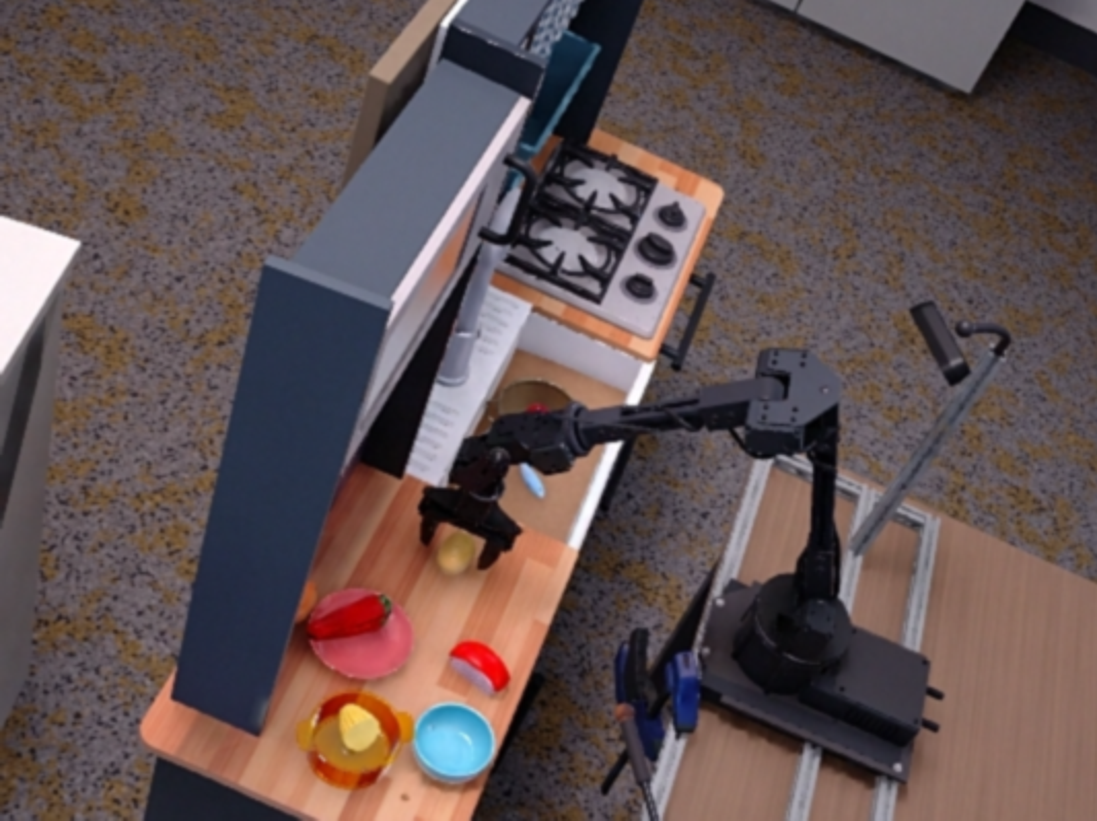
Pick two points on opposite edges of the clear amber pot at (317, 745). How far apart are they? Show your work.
Actual size ≈ 8.5 cm
Opposite edges: (316, 773), (388, 702)
Size in pixels = √((388 − 316)² + (773 − 702)²) = 101 px
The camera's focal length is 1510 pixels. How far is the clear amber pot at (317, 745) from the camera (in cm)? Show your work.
Depth = focal length × actual size / size in pixels = 1510 × 8.5 / 101 = 127.1 cm
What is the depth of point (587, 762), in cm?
202.1
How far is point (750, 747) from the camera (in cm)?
146.5
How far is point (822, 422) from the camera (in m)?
1.255
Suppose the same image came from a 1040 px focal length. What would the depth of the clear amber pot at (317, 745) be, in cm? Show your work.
Depth = focal length × actual size / size in pixels = 1040 × 8.5 / 101 = 87.5 cm
